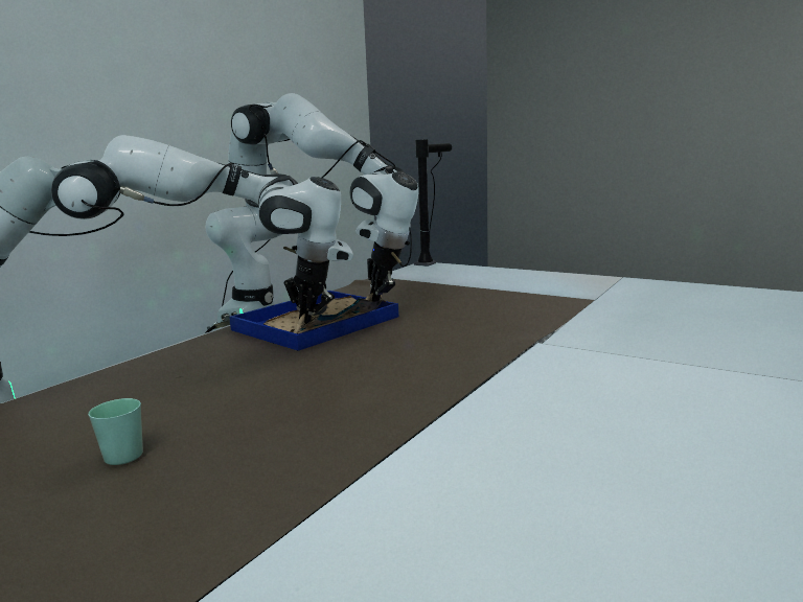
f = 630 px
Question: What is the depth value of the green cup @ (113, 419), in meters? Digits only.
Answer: 0.96

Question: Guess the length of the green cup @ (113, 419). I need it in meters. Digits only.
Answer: 0.11

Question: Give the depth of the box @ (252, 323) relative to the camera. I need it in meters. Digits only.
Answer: 1.61

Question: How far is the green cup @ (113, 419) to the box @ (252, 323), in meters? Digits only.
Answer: 0.66

